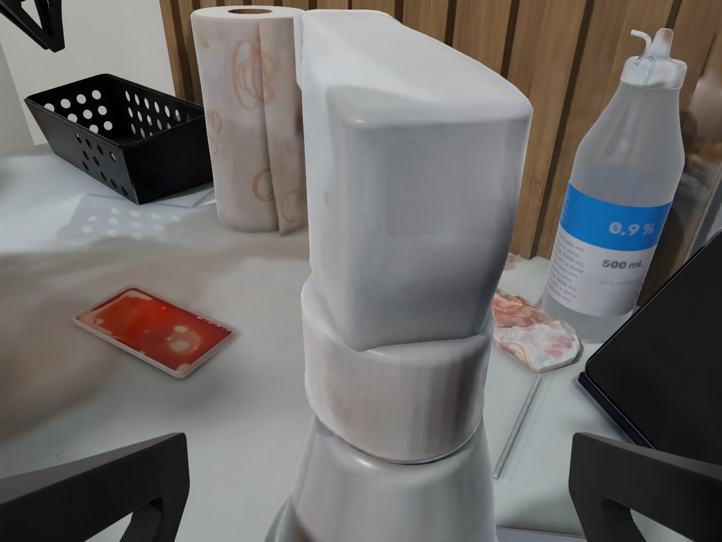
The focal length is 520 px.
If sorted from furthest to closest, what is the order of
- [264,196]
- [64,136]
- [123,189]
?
1. [64,136]
2. [123,189]
3. [264,196]

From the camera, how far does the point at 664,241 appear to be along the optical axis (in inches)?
16.36

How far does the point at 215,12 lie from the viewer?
47.5 centimetres

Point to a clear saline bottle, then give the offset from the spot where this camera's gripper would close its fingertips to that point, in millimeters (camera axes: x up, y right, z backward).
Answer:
[598,222], offset (75, 158, -242)

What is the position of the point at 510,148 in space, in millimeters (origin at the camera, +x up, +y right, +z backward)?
(13, 16, -56)

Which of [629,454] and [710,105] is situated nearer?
[629,454]

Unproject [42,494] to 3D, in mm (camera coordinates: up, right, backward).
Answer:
(-28, -39, -64)

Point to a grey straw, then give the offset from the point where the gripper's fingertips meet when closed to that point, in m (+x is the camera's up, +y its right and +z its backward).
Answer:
(527, 399), offset (-0.045, 0.109, -0.238)

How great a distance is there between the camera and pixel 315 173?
68 mm

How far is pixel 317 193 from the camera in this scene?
6.8cm

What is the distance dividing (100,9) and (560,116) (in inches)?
39.10

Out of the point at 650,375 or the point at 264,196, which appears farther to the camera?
the point at 264,196

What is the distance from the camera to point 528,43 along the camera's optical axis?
44.6 centimetres

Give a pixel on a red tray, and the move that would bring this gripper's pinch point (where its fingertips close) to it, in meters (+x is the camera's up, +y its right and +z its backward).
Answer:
(126, 315), offset (0.005, -0.196, -0.311)

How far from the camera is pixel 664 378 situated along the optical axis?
321 millimetres

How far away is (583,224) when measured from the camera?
36.5 centimetres

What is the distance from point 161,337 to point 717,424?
37.2cm

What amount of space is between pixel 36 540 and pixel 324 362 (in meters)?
0.04

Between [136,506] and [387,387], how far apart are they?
0.05 meters

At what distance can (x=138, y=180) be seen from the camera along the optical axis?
1.905ft
